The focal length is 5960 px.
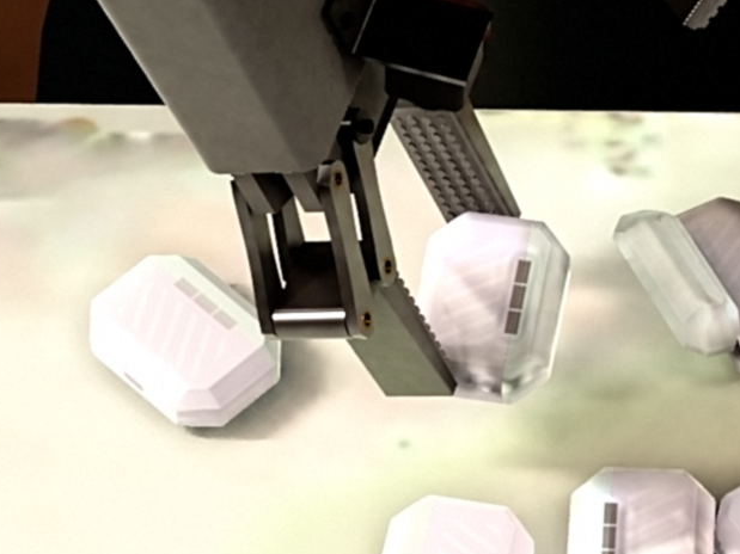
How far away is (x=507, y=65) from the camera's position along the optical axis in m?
2.161

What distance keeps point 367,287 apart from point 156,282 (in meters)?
0.127

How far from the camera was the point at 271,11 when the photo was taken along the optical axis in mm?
1674

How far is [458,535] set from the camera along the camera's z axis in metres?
1.780

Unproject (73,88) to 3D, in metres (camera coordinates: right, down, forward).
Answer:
(-0.126, -0.080, 2.530)

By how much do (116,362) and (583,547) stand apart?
0.529 ft

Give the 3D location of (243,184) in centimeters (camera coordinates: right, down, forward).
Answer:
(-3.7, -2.7, 172.0)

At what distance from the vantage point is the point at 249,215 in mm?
1729

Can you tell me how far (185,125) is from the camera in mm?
1702

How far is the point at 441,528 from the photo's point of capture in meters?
1.782

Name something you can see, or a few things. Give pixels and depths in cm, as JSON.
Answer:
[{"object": "white case", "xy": [472, 285], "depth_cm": 180.1}]

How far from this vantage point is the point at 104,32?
254.7 cm

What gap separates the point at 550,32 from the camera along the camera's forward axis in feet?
6.971
